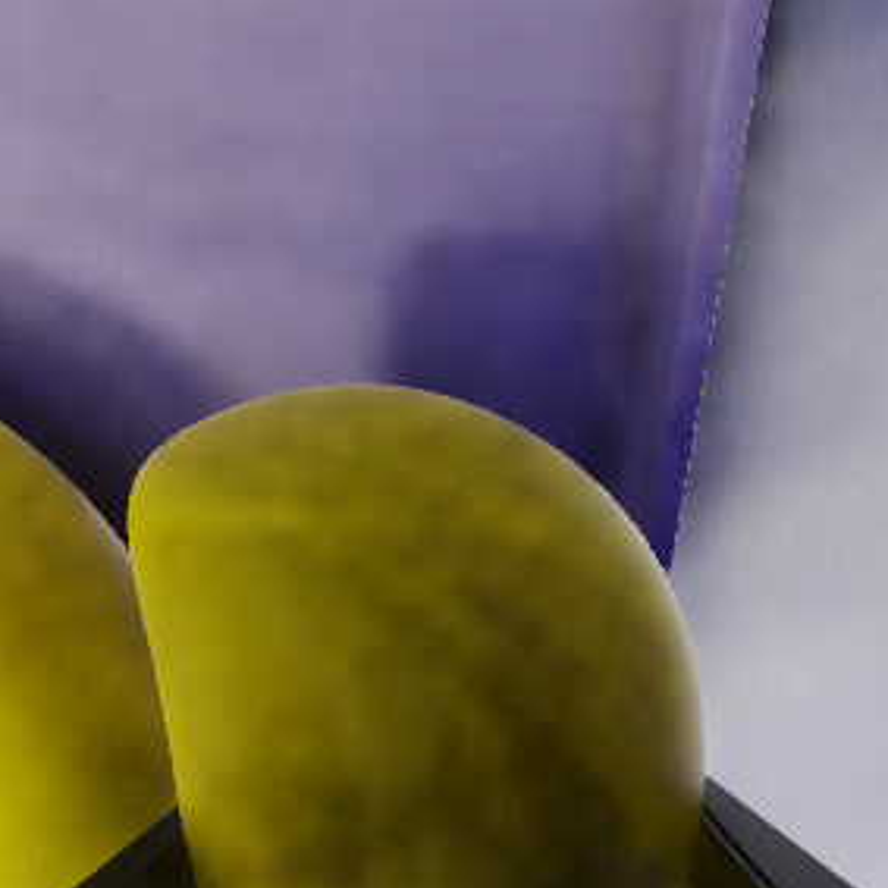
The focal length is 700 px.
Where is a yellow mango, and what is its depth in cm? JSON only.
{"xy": [456, 842], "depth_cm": 5.7}
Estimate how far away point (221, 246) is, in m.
0.093
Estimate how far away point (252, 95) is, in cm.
8.4
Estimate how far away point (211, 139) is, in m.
0.087
